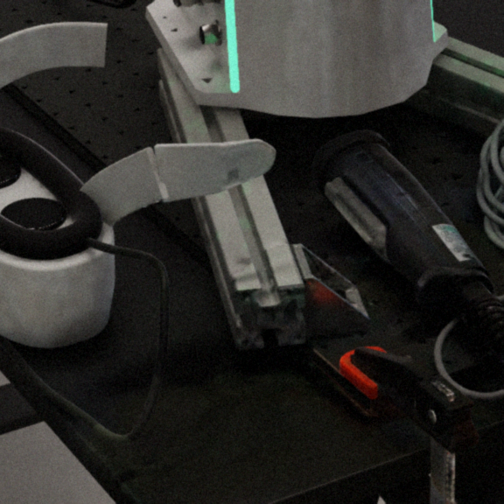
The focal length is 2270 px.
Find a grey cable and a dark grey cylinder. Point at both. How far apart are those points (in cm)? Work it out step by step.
Grey cable: at (482, 180), depth ≈ 140.8 cm
Dark grey cylinder: at (399, 231), depth ≈ 134.4 cm
Difference across the image ≈ 6.6 cm
Depth difference = 140.8 - 134.4 = 6.4 cm
Straight-line distance = sqrt(difference across the image^2 + depth difference^2) = sqrt(6.6^2 + 6.4^2) = 9.2 cm
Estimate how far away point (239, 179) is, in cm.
126.8
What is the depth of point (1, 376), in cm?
256.8
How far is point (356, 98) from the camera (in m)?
1.449
